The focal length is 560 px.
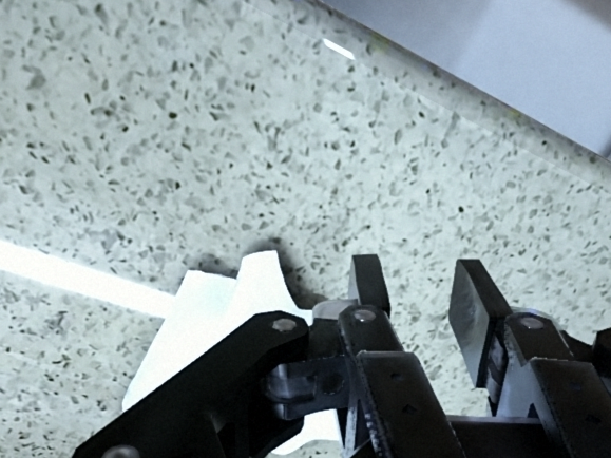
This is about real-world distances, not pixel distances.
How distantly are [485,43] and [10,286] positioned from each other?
0.291 meters

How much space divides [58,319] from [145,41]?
0.117m

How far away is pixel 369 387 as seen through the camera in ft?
0.306

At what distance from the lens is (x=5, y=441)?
0.248 metres

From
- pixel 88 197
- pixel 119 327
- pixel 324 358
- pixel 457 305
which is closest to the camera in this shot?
pixel 324 358

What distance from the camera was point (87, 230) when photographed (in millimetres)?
217

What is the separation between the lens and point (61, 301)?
0.743ft

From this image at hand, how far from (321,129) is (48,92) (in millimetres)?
97

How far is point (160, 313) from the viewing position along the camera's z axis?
236 millimetres

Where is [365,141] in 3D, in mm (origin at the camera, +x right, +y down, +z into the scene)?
(24, -34, 221)

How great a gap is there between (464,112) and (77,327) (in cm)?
18.1

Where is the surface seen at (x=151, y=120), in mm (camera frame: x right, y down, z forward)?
(-56, -39, 205)

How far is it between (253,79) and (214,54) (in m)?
0.016

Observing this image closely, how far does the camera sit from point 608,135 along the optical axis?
383 millimetres

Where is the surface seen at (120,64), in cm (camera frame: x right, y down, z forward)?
(-6.3, -5.6, 19.6)

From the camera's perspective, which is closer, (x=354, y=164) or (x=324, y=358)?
(x=324, y=358)

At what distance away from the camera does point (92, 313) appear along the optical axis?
0.231 metres

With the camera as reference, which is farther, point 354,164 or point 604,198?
point 604,198

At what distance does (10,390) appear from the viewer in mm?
238

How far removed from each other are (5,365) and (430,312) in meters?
0.188

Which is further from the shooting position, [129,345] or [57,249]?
[129,345]

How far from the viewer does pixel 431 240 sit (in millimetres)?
244

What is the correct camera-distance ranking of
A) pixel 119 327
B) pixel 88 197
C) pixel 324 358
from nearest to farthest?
pixel 324 358
pixel 88 197
pixel 119 327
